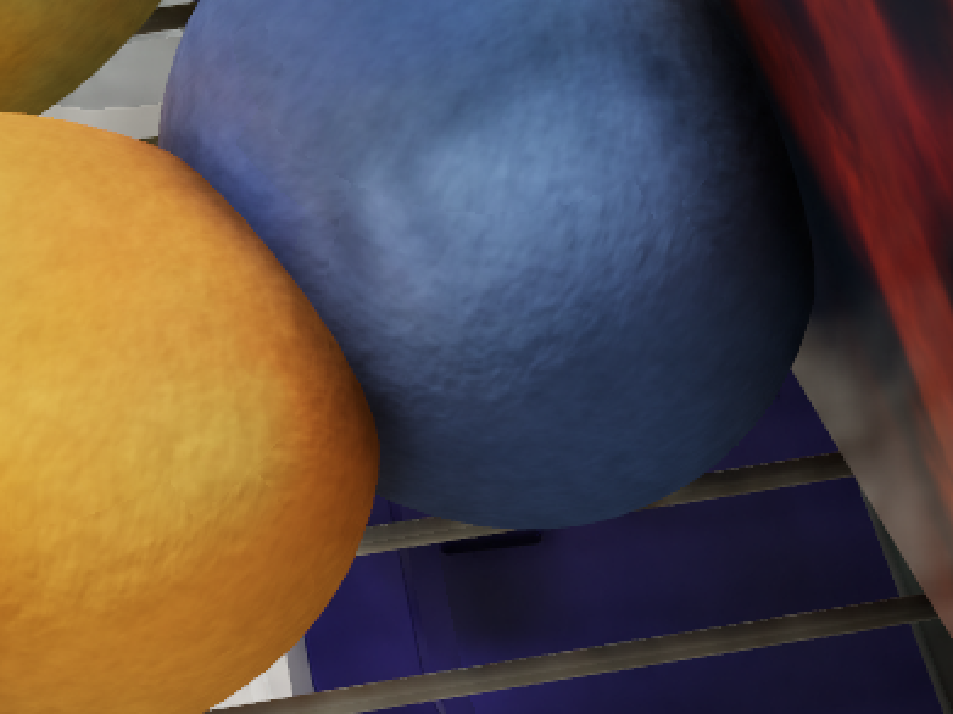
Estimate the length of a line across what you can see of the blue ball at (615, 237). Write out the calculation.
Physical size ≈ 5.2 cm
Edge pixels: (258, 237), (811, 237)
Size in the image = 811 - 258 = 553 px
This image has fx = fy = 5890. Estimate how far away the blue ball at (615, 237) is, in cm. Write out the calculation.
Distance = focal length * physical size / size in the image = 5890 * 5.2 / 553 = 55.4 cm
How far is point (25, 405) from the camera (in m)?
0.518
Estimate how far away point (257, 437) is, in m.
0.524
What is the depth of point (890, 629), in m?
1.011
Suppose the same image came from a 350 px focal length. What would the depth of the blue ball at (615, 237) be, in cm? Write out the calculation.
Distance = focal length * physical size / size in the image = 350 * 5.2 / 553 = 3.3 cm
